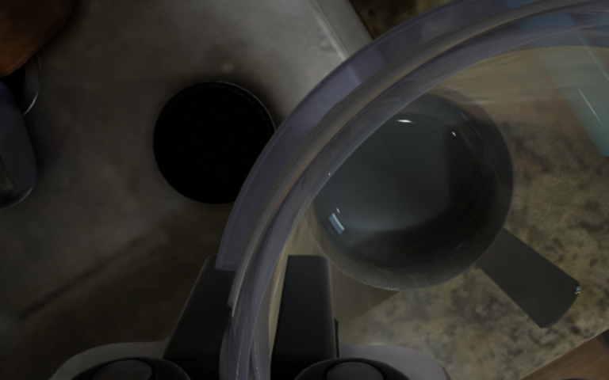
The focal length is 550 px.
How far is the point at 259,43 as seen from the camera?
1.418ft

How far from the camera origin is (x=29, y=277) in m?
0.469

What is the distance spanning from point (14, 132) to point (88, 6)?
4.42 inches

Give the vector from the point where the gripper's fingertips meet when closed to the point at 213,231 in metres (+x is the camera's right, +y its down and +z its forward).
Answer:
(-0.070, 0.014, 0.367)

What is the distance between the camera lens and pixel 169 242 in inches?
18.26

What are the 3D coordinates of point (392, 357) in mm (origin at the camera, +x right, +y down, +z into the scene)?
(10, 19, 63)

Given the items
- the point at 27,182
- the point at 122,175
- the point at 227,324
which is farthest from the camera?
the point at 122,175

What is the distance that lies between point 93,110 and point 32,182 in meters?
0.074

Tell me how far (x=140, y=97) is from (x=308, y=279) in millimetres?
396

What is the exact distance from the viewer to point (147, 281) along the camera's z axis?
0.470 m

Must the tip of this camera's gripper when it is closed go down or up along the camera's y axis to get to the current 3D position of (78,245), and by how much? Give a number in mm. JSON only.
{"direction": "down", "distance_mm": 25}

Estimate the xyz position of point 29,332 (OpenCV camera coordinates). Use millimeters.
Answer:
(-238, 124, 478)

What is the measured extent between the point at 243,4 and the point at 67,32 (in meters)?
0.140

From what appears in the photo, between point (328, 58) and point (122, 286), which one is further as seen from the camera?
point (122, 286)

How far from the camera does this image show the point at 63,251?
465 millimetres

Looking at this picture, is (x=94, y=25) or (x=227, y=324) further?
(x=94, y=25)

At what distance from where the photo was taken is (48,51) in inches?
17.12

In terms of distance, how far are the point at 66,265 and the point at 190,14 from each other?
0.768 ft

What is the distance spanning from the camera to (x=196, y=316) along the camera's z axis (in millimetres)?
67

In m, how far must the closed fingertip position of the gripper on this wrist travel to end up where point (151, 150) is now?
0.379

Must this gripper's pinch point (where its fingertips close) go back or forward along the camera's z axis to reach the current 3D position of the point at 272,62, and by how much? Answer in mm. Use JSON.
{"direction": "forward", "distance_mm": 340}

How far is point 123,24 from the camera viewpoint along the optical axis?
43.0 cm

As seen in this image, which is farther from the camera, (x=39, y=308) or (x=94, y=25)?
(x=39, y=308)

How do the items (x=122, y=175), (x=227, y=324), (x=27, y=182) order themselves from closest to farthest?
1. (x=227, y=324)
2. (x=27, y=182)
3. (x=122, y=175)

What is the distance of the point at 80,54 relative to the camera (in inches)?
17.13

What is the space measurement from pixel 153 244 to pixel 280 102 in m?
0.160

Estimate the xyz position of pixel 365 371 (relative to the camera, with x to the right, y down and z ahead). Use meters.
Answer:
(0.005, 0.016, 0.048)
